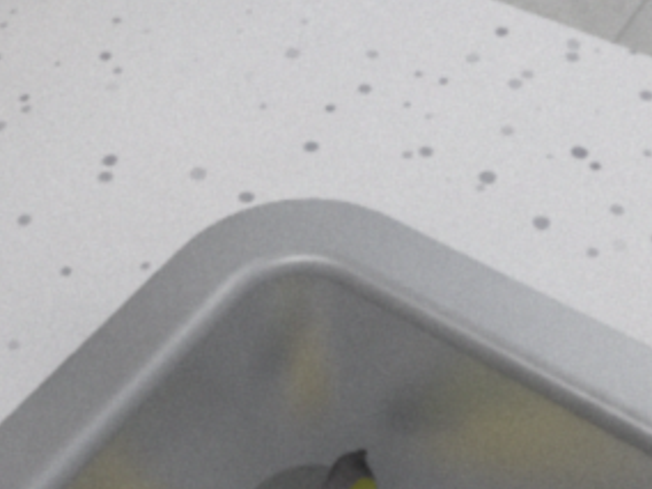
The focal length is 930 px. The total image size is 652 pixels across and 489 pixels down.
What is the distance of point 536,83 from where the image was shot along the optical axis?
0.190 metres

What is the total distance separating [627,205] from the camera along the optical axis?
0.553ft

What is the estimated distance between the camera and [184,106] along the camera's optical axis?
189 mm

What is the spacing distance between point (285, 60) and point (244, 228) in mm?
49

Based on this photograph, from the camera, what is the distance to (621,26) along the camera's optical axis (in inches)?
44.87

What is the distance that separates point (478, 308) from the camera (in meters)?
0.153

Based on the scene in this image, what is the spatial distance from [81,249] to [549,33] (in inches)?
4.31

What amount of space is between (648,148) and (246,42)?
3.44 inches

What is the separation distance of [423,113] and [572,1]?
3.520 ft

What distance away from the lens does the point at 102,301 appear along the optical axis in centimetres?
16.0

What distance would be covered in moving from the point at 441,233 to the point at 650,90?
59 millimetres

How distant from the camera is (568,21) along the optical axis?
114.9cm

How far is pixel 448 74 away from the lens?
19.3 centimetres

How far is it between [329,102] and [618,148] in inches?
2.29

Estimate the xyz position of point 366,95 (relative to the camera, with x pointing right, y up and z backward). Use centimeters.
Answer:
(0.8, 3.1, -19.0)

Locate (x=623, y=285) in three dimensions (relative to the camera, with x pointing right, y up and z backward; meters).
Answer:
(0.051, -0.007, -0.158)

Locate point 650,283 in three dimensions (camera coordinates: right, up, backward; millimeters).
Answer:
(56, -7, -158)

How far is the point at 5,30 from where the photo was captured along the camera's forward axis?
207mm
